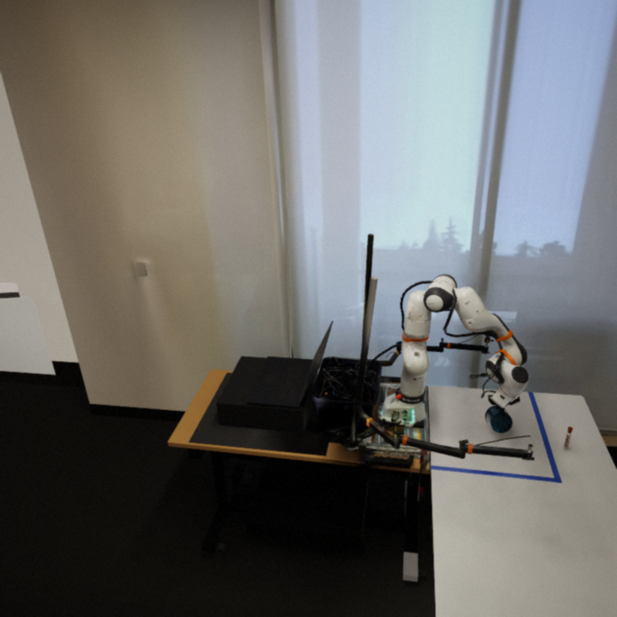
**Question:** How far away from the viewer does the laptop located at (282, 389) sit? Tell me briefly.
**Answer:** 2.58 m.

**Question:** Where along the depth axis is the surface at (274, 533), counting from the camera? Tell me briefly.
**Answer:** About 2.76 m.

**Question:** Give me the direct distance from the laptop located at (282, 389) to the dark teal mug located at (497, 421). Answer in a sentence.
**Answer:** It comes to 0.99 m.

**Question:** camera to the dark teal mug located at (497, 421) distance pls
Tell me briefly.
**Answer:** Maybe 2.41 m.

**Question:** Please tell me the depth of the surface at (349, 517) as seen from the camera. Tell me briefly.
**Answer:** Approximately 2.77 m.

